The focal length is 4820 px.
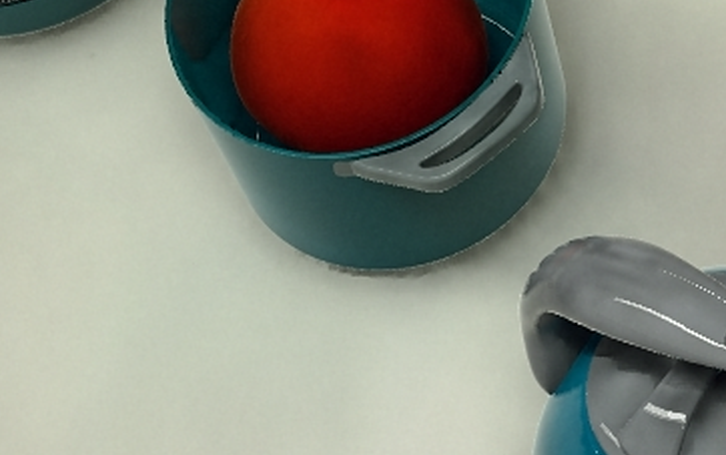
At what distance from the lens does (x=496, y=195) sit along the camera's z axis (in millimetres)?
1469

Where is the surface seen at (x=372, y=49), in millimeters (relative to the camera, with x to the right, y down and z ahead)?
(3, -54, 1449)

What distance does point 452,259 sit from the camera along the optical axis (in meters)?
1.492

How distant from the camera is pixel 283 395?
58.29 inches

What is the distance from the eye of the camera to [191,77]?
146.9 cm

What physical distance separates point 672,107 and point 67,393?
0.209 meters

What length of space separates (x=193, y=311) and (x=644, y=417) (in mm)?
199

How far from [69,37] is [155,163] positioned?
0.194 feet

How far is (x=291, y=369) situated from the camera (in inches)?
58.45

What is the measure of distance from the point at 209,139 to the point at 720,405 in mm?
242

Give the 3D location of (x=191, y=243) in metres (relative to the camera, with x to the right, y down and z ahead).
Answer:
(-0.054, 0.005, 1.515)

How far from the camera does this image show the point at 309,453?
1469 millimetres

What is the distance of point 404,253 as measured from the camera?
1.476 metres

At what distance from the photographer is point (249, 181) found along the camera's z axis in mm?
1465

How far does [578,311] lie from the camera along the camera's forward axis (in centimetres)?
133.5

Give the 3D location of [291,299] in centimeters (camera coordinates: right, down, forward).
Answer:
(-2.2, 2.2, 149.7)

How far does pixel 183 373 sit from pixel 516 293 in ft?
0.349
